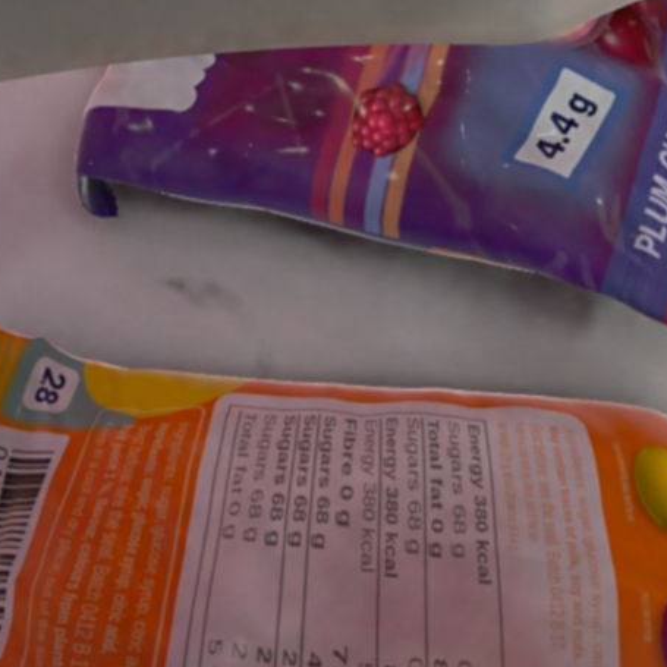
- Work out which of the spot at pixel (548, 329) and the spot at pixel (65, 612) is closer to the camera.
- The spot at pixel (65, 612)
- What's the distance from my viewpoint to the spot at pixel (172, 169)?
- Roughly 14.0 cm
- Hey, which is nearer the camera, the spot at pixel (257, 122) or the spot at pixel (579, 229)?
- The spot at pixel (579, 229)
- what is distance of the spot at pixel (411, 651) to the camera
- Roughly 8.2 cm
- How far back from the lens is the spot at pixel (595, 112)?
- Roughly 12.2 cm
